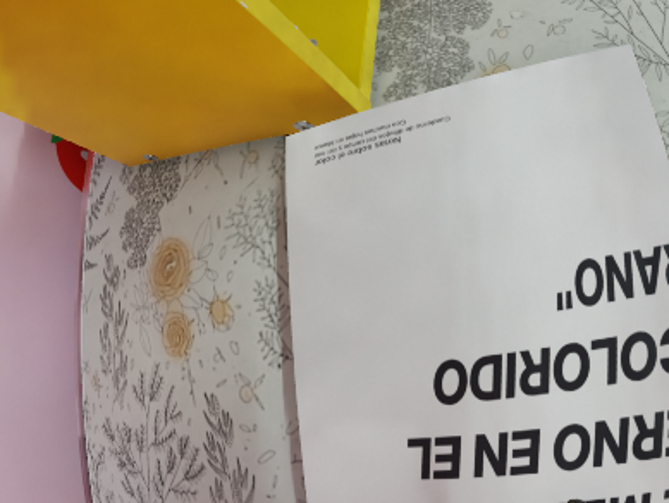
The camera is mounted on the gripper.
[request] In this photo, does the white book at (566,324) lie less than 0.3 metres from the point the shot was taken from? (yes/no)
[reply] yes
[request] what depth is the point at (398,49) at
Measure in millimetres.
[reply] 246
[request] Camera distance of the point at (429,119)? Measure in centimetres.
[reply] 19
